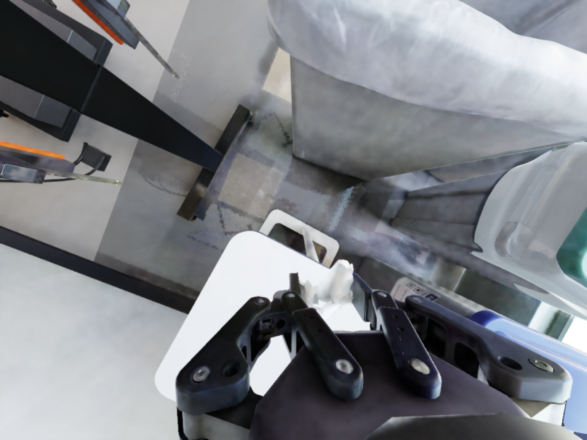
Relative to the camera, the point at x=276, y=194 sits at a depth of 93.2 cm.
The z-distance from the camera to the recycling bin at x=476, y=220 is 53.7 cm.
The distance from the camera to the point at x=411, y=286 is 57.7 cm.
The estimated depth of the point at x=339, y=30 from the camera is 19.4 cm.
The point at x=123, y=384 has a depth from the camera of 52.9 cm.
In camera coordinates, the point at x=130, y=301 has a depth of 80.3 cm.
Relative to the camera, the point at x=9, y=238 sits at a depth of 85.7 cm.
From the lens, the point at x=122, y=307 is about 76.2 cm away.
